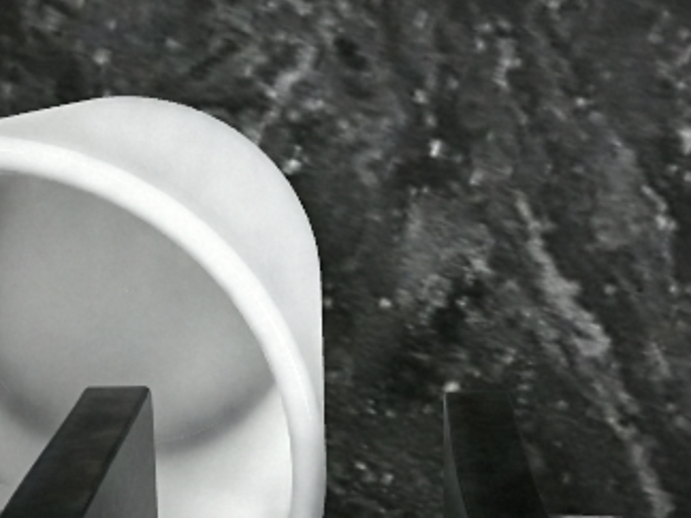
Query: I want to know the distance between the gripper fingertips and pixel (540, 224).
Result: about 85 mm
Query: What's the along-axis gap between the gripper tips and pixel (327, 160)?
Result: about 76 mm
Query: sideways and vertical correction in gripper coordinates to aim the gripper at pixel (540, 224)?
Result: right: 37 mm, then up: 11 mm
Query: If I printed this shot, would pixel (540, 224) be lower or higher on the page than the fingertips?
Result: higher
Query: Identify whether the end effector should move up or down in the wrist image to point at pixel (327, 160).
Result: up
